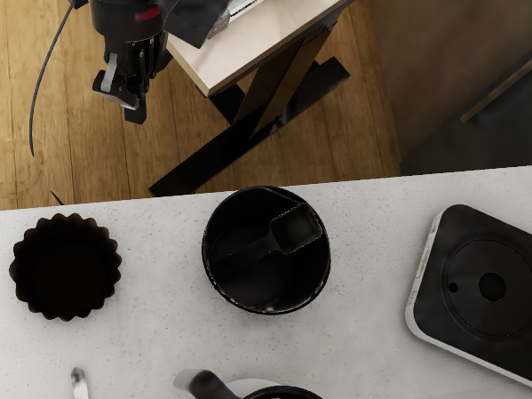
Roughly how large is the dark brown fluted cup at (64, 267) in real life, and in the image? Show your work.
True size: about 11.3 cm
Edges: (14, 281), (116, 253)
Size in the image = sqrt((116 - 14)^2 + (281 - 253)^2) = 106 px
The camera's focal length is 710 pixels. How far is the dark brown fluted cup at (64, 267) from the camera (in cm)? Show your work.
Depth = focal length * true size / size in the image = 710 * 11.3 / 106 = 75.7 cm
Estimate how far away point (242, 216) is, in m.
0.84
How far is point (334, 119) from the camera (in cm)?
196.3
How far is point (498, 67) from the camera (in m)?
1.37
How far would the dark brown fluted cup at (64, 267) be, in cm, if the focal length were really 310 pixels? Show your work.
Depth = focal length * true size / size in the image = 310 * 11.3 / 106 = 33.0 cm
